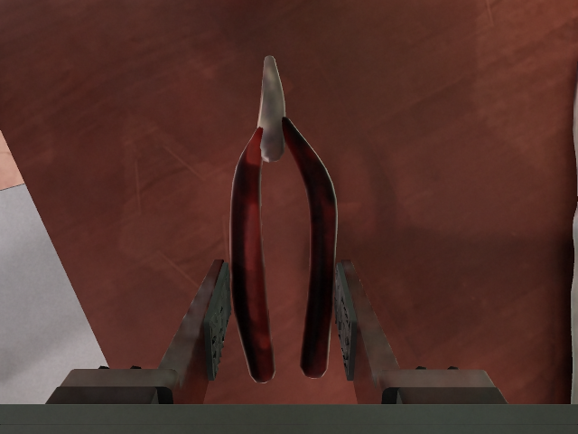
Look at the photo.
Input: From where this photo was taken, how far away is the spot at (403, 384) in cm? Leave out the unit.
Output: 9.8
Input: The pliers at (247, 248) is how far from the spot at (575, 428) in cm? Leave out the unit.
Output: 12.2
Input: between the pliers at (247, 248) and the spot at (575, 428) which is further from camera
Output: pliers at (247, 248)
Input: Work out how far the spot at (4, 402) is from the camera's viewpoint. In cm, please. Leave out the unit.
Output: 69.0
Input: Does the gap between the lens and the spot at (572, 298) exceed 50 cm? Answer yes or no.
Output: no
